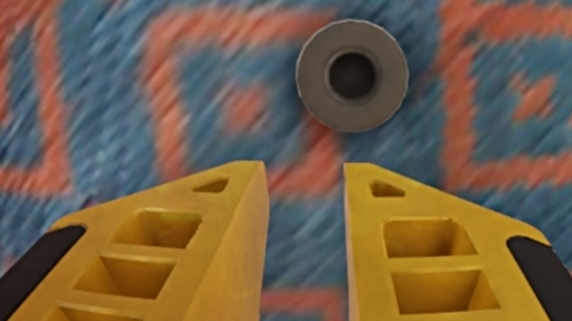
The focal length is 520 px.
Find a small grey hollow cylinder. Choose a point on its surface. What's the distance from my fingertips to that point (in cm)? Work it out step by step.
Where the fingertips would meet: pixel (302, 182), depth ≈ 9.4 cm
Small grey hollow cylinder: pixel (356, 93), depth ≈ 11.6 cm
Ahead = object depth − fingertip depth = 11.6 − 9.4 = 2.2 cm
Right of the fingertips ≈ 1.0 cm
Down from the fingertips ≈ -1.6 cm
Straight-line distance = √(ahead² + right² + down²) = √(2.2² + 1.0² + (-1.6)²) = 2.9 cm
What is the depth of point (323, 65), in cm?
10.7
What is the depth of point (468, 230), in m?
0.066
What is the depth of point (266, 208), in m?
0.096
